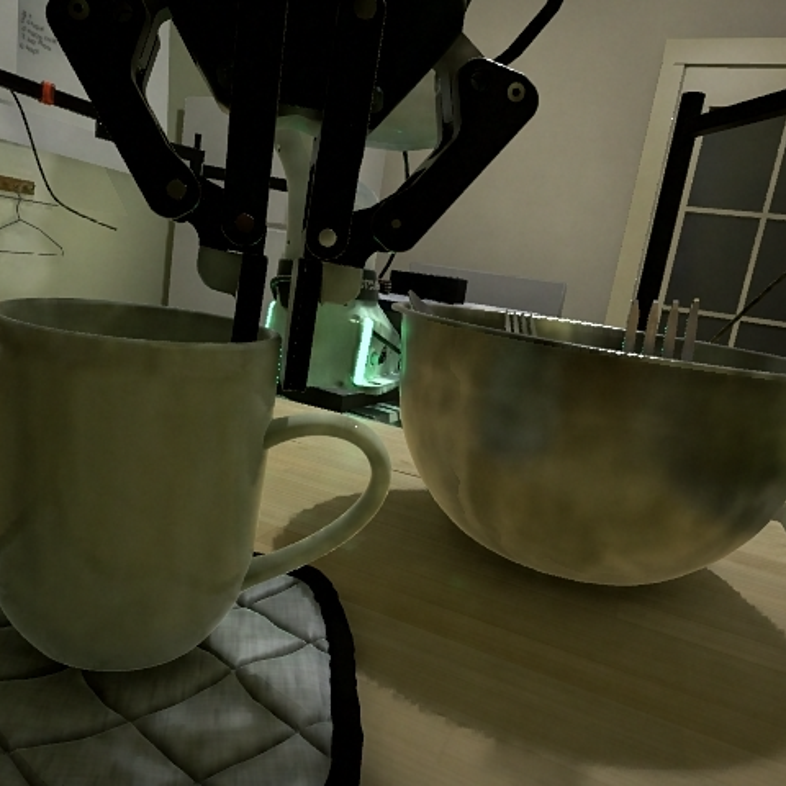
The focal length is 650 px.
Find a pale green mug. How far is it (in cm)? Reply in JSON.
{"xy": [74, 395], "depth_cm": 15.4}
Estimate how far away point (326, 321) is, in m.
0.75
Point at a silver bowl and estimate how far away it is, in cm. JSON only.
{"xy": [577, 498], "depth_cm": 26.1}
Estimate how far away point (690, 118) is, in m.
0.89
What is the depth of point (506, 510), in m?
0.28
